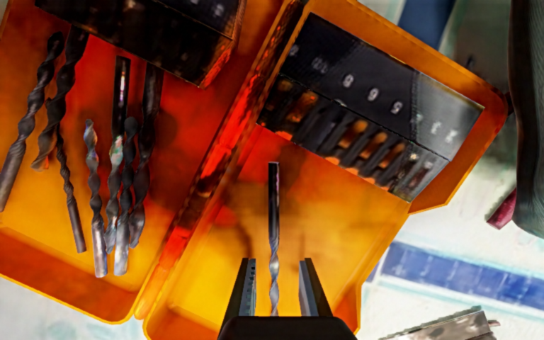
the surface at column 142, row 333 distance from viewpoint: 15.4 cm.
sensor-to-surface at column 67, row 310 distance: 15.1 cm.
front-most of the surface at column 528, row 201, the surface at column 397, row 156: The surface at column 528, row 201.
